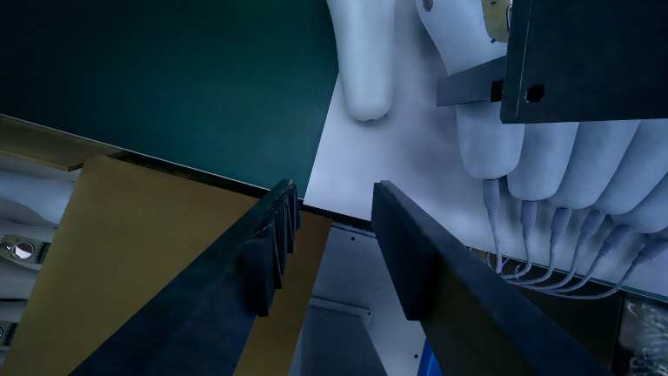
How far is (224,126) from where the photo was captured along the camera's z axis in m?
0.178

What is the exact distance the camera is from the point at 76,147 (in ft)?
0.546

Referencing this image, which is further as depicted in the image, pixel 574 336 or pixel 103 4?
pixel 574 336

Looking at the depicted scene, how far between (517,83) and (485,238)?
191 mm

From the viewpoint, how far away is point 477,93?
0.128 meters

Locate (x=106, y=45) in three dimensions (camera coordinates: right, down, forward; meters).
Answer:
(-0.188, -0.118, 0.168)

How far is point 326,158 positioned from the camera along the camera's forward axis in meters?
0.187

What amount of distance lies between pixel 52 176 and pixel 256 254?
62.0cm

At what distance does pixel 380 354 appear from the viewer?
507 mm

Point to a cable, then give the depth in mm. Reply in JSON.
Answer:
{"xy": [551, 266], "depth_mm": 206}

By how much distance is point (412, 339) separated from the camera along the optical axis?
520mm

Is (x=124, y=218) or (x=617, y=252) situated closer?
(x=124, y=218)

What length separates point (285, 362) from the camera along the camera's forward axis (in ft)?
0.559

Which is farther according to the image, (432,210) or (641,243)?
(641,243)

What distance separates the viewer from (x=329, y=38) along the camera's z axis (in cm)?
19.4

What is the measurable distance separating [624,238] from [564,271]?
63mm

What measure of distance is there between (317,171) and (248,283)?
0.149 metres

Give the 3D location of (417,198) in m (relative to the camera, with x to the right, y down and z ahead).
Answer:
(0.082, 0.011, 0.198)

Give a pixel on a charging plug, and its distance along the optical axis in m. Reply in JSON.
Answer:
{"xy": [488, 185], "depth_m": 0.166}
